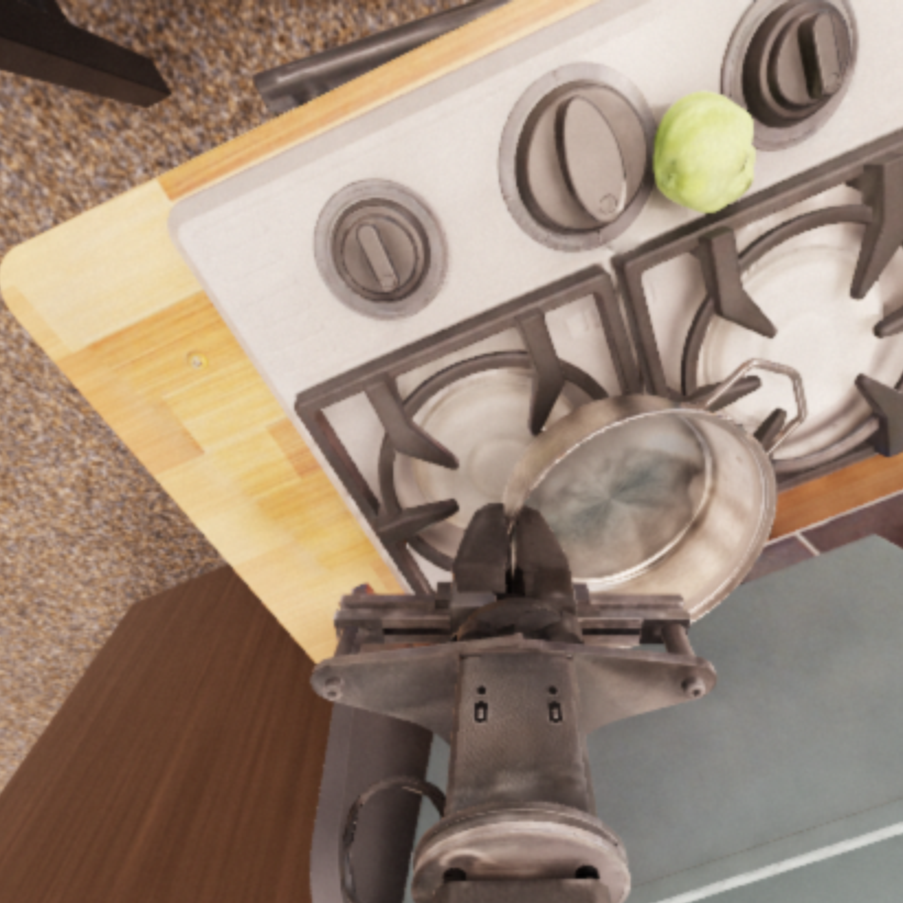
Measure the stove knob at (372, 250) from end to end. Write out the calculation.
Actual size ≈ 3.5 cm
Edge pixels: (329, 250), (430, 250)
Apparent size = 430 - 329 = 101 px
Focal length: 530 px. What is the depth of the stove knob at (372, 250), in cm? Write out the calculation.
Depth = focal length * actual size / apparent size = 530 * 3.5 / 101 = 18.4 cm
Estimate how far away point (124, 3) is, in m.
0.55
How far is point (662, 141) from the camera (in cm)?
17.8
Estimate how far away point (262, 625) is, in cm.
70.3
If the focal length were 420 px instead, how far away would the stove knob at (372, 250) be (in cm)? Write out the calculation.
Depth = focal length * actual size / apparent size = 420 * 3.5 / 101 = 14.6 cm
